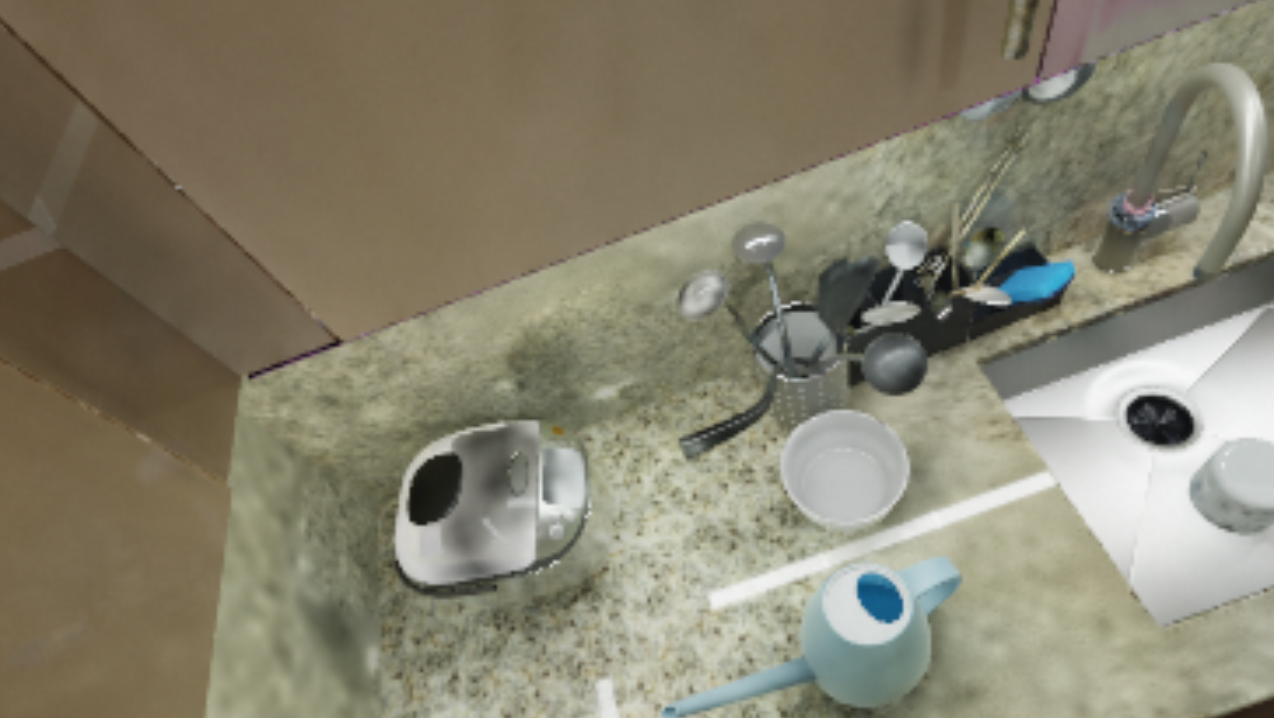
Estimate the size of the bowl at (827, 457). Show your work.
Actual size ≈ 15.4 cm
Edges: (801, 427), (888, 514)
Apparent size = √((888 − 801)² + (514 − 427)²) = 123 px
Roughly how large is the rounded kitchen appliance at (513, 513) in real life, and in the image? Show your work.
Actual size ≈ 24.8 cm
Edges: (399, 513), (611, 513)
Apparent size = 611 − 399 = 212 px
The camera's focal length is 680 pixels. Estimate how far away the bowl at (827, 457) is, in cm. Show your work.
Distance from the camera = focal length × actual size ÷ apparent size = 680 × 15.4 ÷ 123 = 85.1 cm
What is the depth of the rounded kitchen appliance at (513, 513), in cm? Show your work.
Distance from the camera = focal length × actual size ÷ apparent size = 680 × 24.8 ÷ 212 = 79.5 cm
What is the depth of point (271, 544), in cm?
78.0
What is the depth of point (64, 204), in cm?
29.4
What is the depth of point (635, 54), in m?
0.309
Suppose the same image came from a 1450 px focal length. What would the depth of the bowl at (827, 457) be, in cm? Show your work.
Distance from the camera = focal length × actual size ÷ apparent size = 1450 × 15.4 ÷ 123 = 181.5 cm
